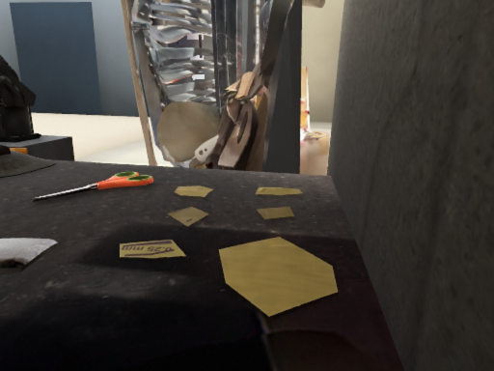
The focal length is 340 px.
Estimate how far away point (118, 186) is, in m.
0.345
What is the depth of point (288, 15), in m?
0.609
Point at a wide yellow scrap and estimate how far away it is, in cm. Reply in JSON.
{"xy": [289, 278], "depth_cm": 18.2}
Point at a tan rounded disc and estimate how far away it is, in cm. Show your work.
Position in the image: (195, 126)
Endpoints: (156, 127), (214, 136)
Apparent span = √((214 − 156)² + (136 − 127)²) = 59 px
Real span ≈ 14.2 cm
Depth = focal length × real span ÷ apparent span = 340 × 14.2 ÷ 59 = 81.8 cm
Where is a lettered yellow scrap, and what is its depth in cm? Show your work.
Position in the image: (140, 250)
Endpoints: (119, 251), (179, 247)
Apparent span = √((179 − 119)² + (251 − 247)²) = 60 px
Real span ≈ 3.6 cm
Depth = focal length × real span ÷ apparent span = 340 × 3.6 ÷ 60 = 20.4 cm
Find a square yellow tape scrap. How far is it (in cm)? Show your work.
Position in the image: (288, 214)
Endpoints: (260, 214), (292, 211)
Apparent span = √((292 − 260)² + (214 − 211)²) = 32 px
Real span ≈ 2.8 cm
Depth = focal length × real span ÷ apparent span = 340 × 2.8 ÷ 32 = 29.7 cm
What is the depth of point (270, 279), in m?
0.181
